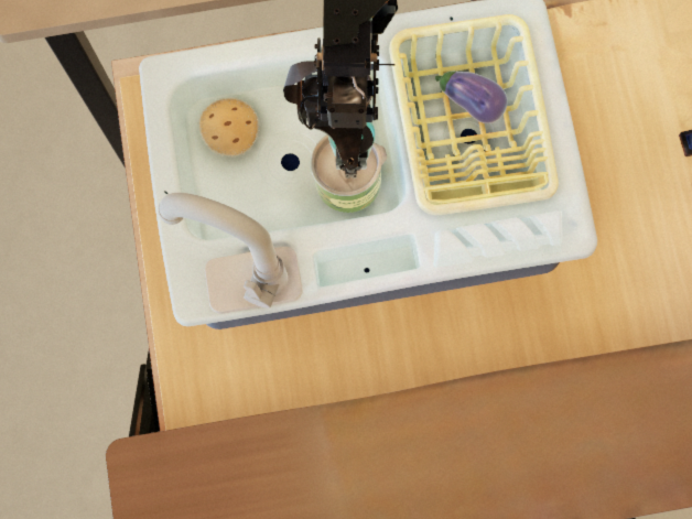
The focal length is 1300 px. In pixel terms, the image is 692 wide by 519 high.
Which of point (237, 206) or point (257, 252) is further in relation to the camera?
point (237, 206)

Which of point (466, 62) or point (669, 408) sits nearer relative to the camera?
point (669, 408)

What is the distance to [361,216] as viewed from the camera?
4.089ft

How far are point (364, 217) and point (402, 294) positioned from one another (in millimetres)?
86

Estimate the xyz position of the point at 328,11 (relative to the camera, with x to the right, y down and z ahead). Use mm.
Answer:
(-13, -182, 953)

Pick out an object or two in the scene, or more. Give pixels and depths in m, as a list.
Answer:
- grey faucet (267, 271): 1.101 m
- yellow dish rack (436, 204): 1.193 m
- purple eggplant (492, 107): 1.216 m
- orange-brown cookie (218, 119): 1.241 m
- green can (372, 193): 1.220 m

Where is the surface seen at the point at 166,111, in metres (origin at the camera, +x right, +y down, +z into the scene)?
(-0.167, -0.138, 1.217)

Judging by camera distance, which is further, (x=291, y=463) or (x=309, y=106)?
(x=291, y=463)

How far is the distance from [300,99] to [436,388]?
0.930 ft

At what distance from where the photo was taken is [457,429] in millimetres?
1123

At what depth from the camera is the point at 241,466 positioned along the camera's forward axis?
1121 mm

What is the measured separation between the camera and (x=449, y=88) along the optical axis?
1236 millimetres

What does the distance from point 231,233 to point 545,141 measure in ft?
1.114

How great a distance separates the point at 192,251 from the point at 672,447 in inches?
18.03

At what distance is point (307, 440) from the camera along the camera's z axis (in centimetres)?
112.5

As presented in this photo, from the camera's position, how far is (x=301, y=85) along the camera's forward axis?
3.403 feet

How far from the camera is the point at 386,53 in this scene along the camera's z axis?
122.4 cm

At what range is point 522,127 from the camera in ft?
4.036
